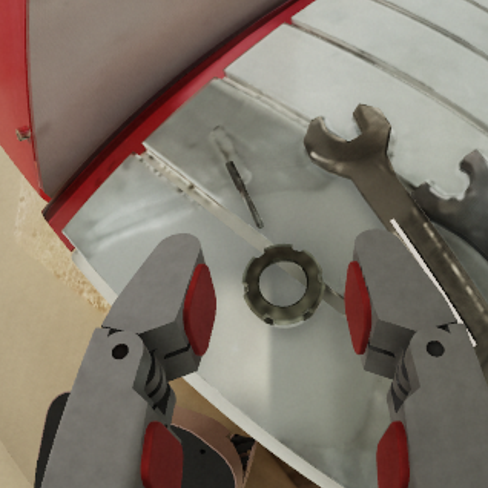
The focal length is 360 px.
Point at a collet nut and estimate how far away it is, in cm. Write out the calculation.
Position in the image: (296, 310)
Endpoints: (254, 314), (313, 256)
Size in pixels = √((313 − 254)² + (314 − 256)²) = 83 px
True size ≈ 4.3 cm
Depth = focal length × true size ÷ size in pixels = 360 × 4.3 ÷ 83 = 18.7 cm
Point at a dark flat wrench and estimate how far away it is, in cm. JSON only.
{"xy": [474, 215], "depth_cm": 21.1}
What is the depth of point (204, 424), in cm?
74.4
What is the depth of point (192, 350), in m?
0.127
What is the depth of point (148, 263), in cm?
13.1
